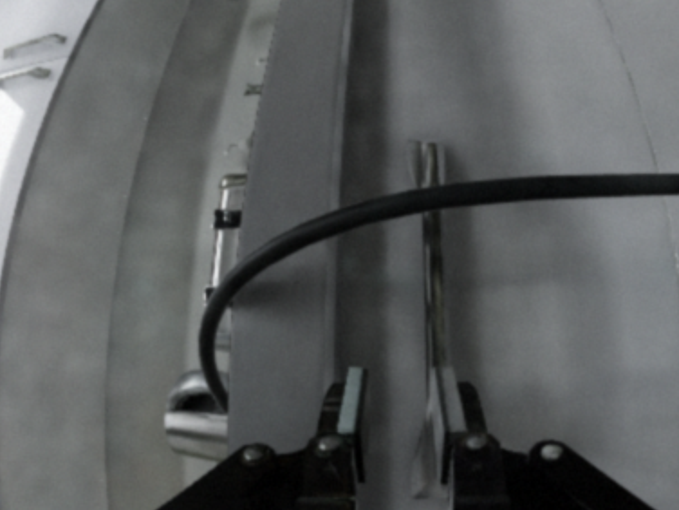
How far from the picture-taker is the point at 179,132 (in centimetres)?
96.4

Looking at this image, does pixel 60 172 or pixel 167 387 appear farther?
pixel 167 387

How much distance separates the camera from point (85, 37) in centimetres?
66.5

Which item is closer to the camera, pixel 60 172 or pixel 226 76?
pixel 60 172

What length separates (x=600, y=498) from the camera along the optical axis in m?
0.073

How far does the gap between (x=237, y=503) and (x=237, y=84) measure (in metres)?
1.048

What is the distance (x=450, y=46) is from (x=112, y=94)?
0.823 meters

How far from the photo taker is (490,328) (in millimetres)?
193

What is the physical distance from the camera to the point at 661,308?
188 mm

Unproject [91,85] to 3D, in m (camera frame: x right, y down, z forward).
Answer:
(-0.503, -0.321, 0.718)

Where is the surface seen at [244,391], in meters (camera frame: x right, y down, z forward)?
(-0.038, 0.053, 0.162)

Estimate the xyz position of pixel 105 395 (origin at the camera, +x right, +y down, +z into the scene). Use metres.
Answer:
(-0.507, 0.299, 0.807)

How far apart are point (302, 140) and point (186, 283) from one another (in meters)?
0.745

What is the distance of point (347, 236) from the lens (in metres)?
0.209

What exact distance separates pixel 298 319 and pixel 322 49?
13.6 cm

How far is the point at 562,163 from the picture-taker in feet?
0.701

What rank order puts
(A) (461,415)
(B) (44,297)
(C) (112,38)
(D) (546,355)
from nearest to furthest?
(A) (461,415) < (D) (546,355) < (B) (44,297) < (C) (112,38)

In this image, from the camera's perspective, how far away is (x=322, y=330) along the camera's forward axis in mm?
167

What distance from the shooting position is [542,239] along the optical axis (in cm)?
20.3

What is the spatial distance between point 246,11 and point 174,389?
997 mm

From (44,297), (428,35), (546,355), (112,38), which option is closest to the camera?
(546,355)

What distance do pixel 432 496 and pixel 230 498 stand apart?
119 mm

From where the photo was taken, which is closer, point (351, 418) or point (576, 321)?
point (351, 418)
